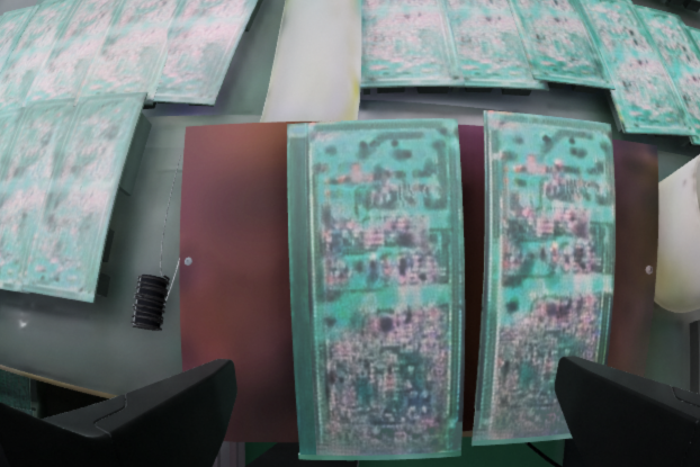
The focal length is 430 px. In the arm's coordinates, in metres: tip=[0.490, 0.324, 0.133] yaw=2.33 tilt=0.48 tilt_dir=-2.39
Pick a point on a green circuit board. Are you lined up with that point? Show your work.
Green circuit board: pixel (347, 330)
Where the gripper would land: (388, 378)
Error right in the picture ≈ -0.017 m
Error up in the picture ≈ 0.019 m
Picture right, in the arm's axes = (cos(yaw), sin(yaw)) = (cos(2.33), sin(2.33)) = (-0.688, 0.725)
Picture up, in the arm's axes = (-sin(yaw), cos(yaw)) = (-0.725, -0.688)
Move = error right * picture right + error up * picture up = -0.017 * (-0.688, 0.725) + 0.019 * (-0.725, -0.688) = (-0.002, -0.025) m
Target = tip + move = (0.490, 0.324) + (-0.002, -0.025) = (0.488, 0.299) m
Length of the move = sqrt((-0.002)^2 + (-0.025)^2) = 0.025 m
Lined up (within 0.02 m)? 0.025 >= 0.02, so no
